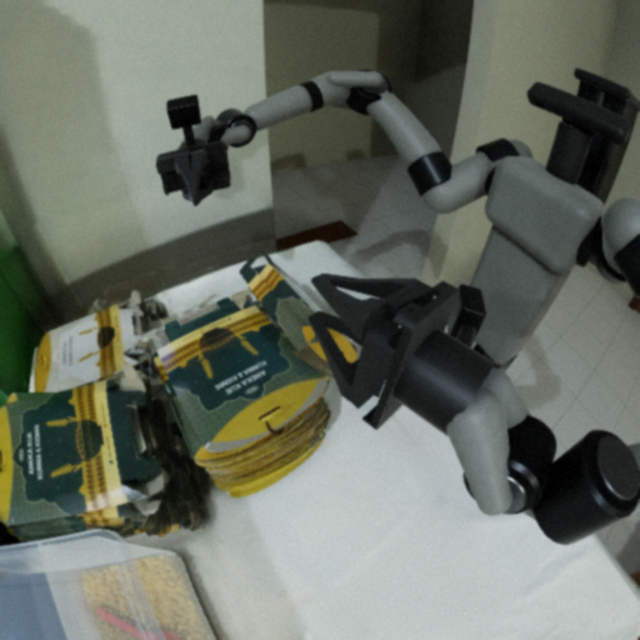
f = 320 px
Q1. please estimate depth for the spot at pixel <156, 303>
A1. 557 millimetres

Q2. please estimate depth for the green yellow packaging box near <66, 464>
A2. 234 millimetres

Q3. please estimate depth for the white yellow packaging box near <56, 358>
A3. 400 millimetres

